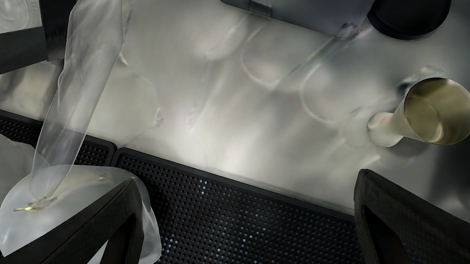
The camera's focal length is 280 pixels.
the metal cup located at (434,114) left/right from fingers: Right 20 cm
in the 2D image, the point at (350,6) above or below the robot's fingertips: Above
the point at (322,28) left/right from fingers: Right 11 cm
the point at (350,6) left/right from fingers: Right 13 cm
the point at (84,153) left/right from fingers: Left 19 cm
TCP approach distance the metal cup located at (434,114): 17 cm
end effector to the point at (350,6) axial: 26 cm
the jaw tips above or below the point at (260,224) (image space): Above
